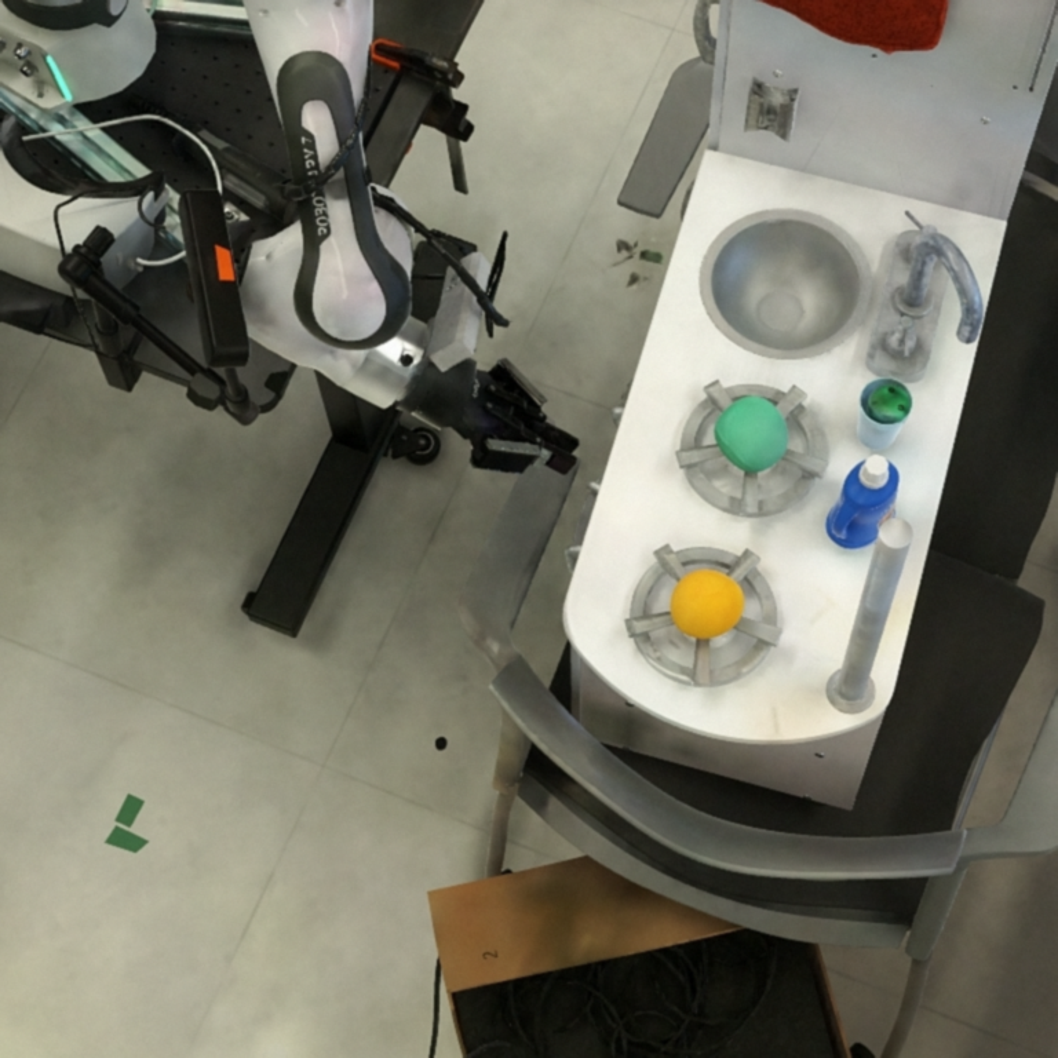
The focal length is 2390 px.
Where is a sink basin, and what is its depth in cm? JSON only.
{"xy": [802, 277], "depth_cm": 233.7}
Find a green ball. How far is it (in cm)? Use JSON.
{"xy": [747, 441], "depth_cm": 214.3}
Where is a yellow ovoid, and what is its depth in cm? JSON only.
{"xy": [700, 608], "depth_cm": 207.7}
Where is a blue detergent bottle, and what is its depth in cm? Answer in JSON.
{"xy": [864, 514], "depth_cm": 209.6}
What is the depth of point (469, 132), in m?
2.60
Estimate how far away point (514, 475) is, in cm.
317.5
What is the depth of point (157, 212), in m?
2.37
